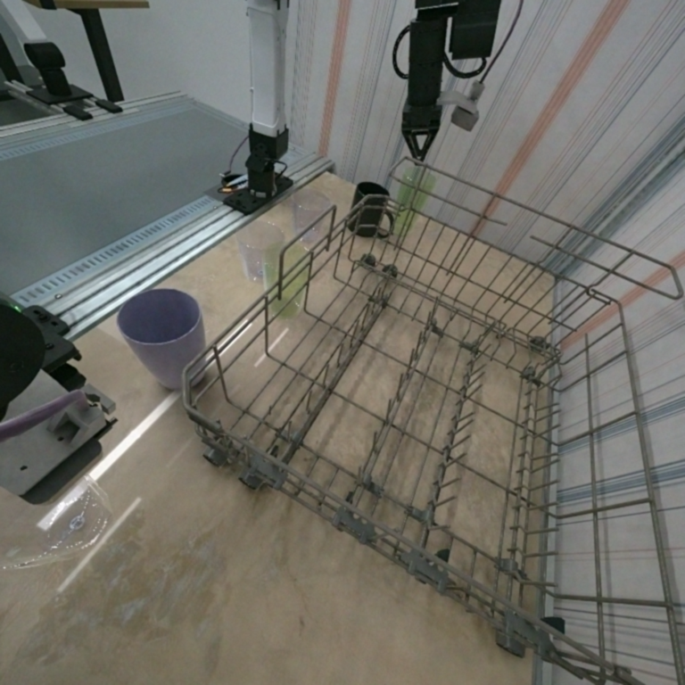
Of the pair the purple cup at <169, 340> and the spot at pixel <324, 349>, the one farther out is the spot at pixel <324, 349>.
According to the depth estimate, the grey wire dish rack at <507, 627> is 28.6 centimeters from the camera.
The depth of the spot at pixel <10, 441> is 17.5 centimeters.
